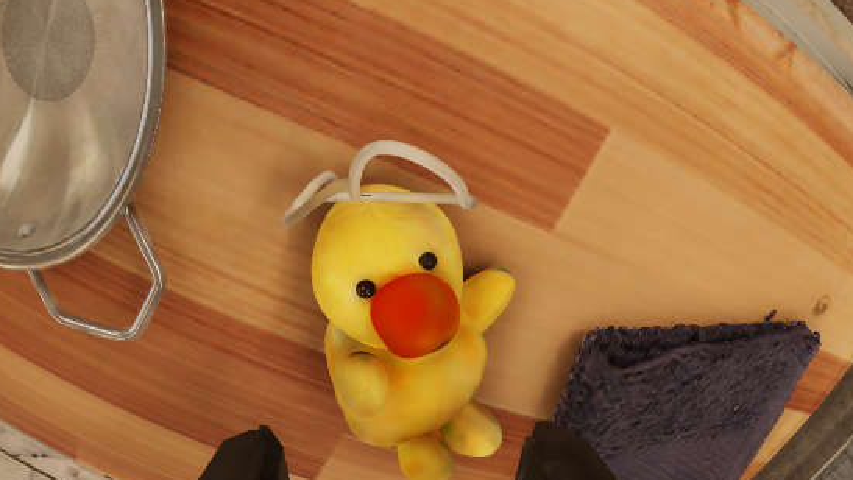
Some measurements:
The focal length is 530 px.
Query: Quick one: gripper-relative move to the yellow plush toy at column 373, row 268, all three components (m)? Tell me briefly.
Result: You'd move 0.007 meters left, 0.042 meters up and 0.014 meters forward.
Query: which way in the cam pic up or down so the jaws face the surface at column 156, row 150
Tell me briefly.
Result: Up, as the camera sees it.
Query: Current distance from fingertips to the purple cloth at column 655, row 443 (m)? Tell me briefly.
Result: About 0.108 meters straight-line.
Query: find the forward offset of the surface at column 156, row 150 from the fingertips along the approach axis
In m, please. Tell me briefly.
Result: The surface at column 156, row 150: 0.043 meters.
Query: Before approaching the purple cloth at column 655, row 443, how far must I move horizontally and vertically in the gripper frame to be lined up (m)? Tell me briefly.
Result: Move 0.090 meters right and 0.047 meters down.
